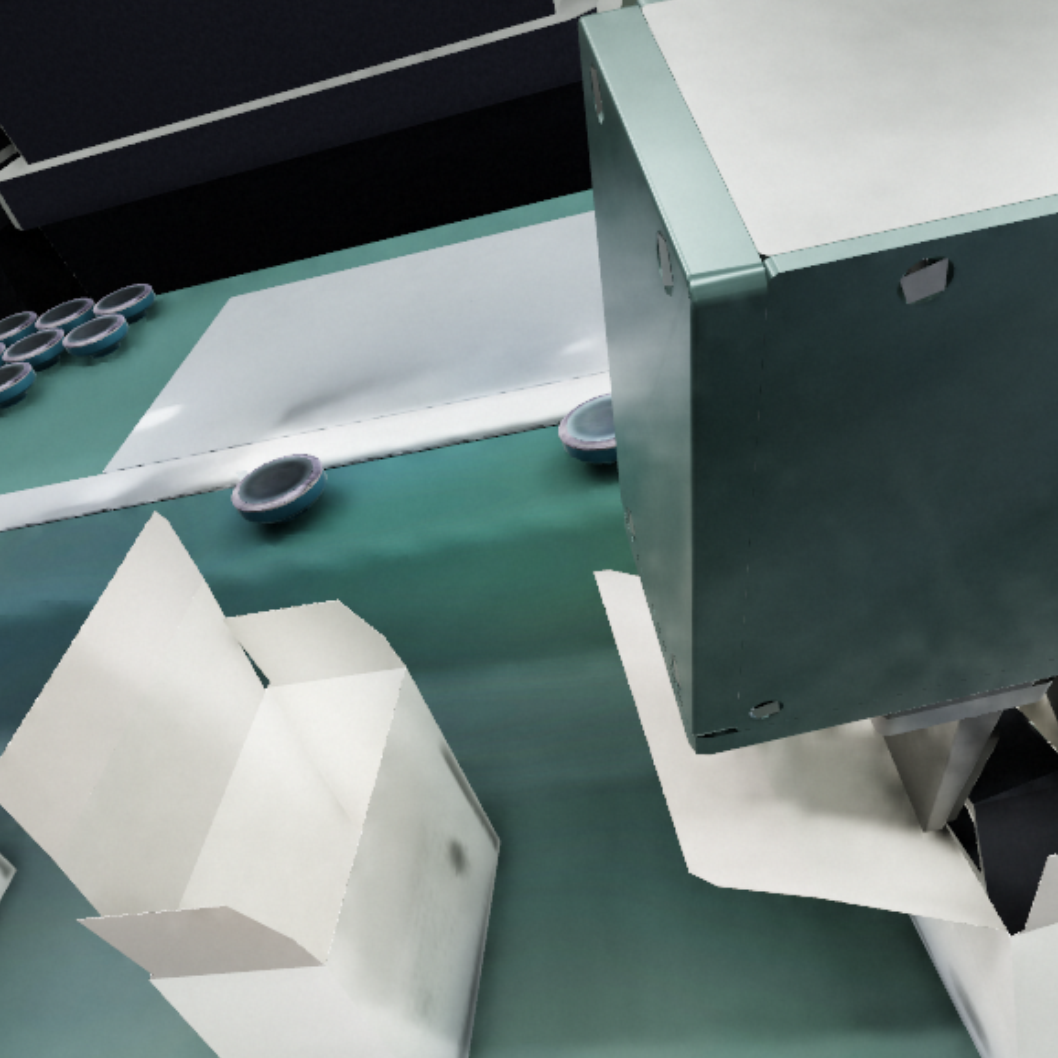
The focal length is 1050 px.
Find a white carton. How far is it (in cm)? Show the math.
Position in the image: (257, 811)
Opposite edges: (150, 975), (424, 701)
Size in the image = sqrt((424 - 150)^2 + (975 - 701)^2) = 387 px
Physical size ≈ 11.0 cm
Depth = focal length * physical size / size in the image = 1050 * 11.0 / 387 = 29.8 cm
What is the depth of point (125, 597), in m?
0.269
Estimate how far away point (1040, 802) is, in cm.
21.6
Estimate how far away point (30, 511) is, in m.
0.691
